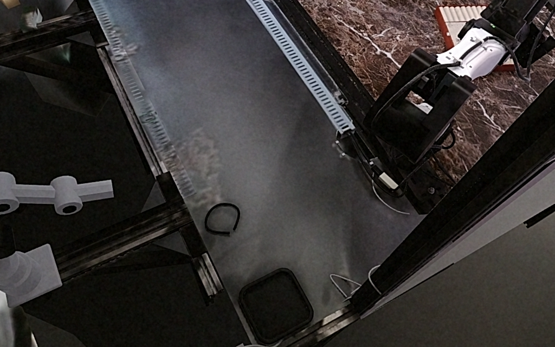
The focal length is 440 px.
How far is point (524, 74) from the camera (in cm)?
109.8
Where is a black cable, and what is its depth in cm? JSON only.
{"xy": [227, 203], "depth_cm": 86.4}
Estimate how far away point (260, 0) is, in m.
1.155
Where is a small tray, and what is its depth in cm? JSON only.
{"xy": [285, 309], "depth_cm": 77.7}
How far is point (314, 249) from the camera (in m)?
0.836
